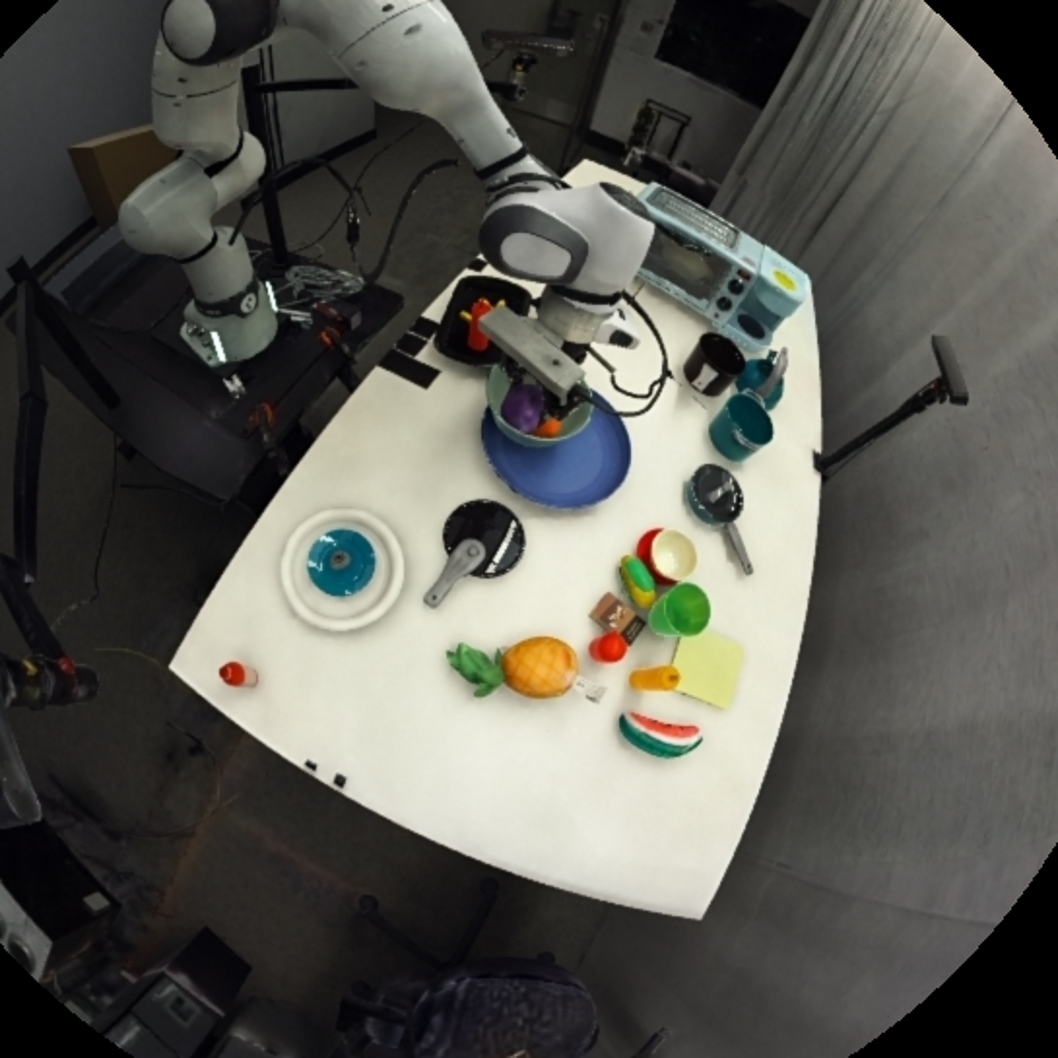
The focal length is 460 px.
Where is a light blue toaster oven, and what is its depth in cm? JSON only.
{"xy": [727, 284], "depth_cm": 83.1}
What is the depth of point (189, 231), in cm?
45.2
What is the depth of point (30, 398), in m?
0.303
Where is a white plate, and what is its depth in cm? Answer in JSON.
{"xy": [303, 589], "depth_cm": 59.4}
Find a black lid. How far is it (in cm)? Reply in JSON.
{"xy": [482, 538], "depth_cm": 65.3}
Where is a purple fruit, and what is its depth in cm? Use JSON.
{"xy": [515, 402], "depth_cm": 63.4}
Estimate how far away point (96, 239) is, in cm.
90.0
